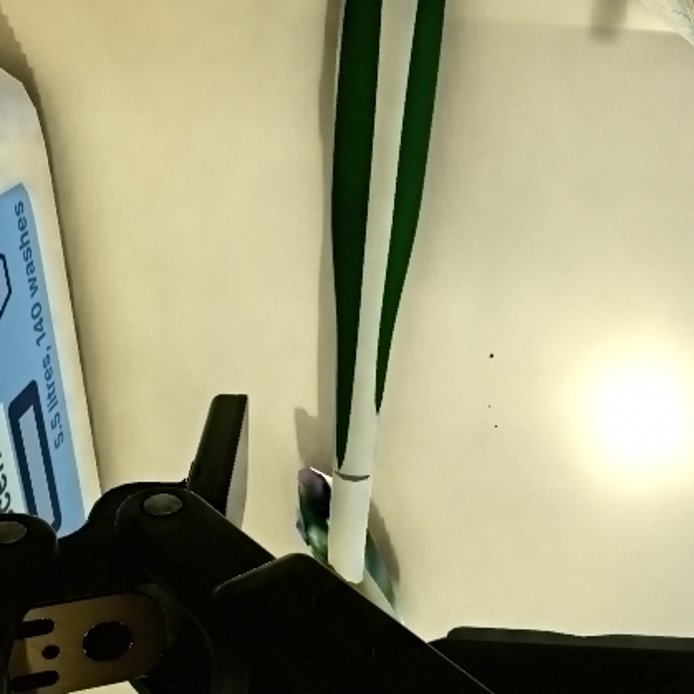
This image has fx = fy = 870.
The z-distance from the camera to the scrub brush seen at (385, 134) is 216 mm.
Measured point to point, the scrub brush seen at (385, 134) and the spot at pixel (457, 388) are 96 mm apart.
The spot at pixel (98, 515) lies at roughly 118 mm from the camera.
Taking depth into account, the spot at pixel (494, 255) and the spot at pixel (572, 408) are 56 mm apart.
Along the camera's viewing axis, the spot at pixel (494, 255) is 261 mm out.
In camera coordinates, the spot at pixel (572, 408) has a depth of 277 mm.
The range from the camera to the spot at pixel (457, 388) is 282 mm.
